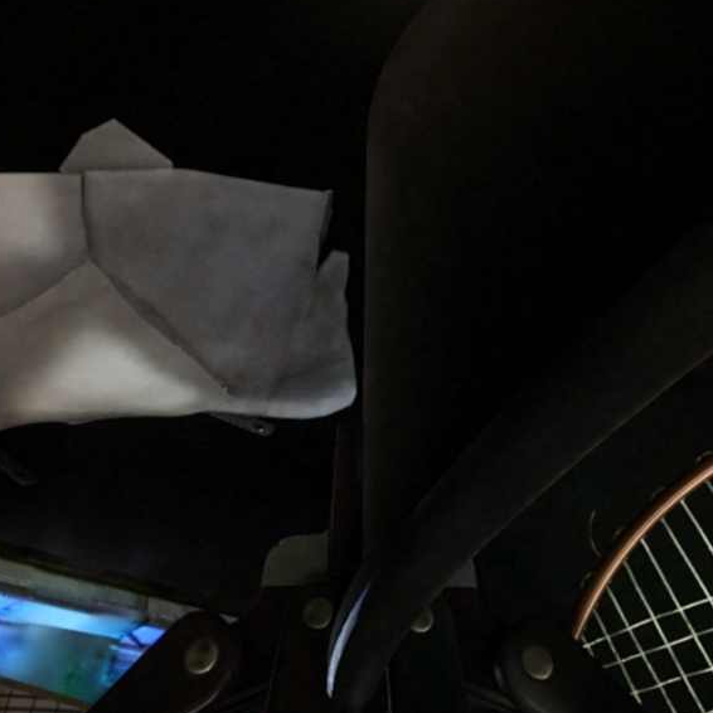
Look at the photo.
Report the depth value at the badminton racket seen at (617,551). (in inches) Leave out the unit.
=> 6.1
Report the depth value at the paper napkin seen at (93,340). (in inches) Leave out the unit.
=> 14.2
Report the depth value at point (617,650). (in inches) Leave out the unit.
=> 7.8
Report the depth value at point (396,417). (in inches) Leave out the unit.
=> 3.1
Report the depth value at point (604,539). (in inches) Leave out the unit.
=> 8.9
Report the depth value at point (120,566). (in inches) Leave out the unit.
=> 25.2
